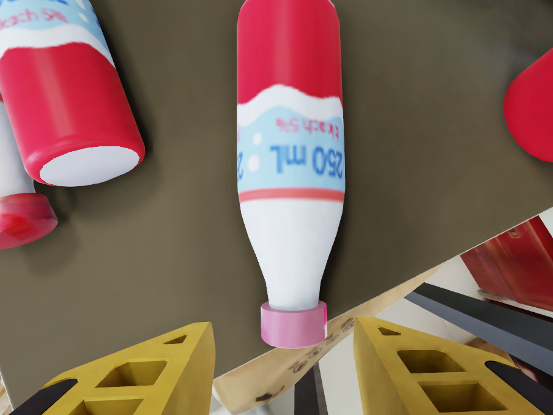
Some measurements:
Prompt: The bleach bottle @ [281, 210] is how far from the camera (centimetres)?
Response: 11.2

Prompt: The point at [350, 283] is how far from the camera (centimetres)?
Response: 14.6

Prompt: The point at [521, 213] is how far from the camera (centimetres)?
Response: 14.4

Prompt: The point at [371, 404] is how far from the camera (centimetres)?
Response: 7.4

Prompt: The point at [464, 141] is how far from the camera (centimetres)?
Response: 14.9

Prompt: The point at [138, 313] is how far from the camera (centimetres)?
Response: 15.0

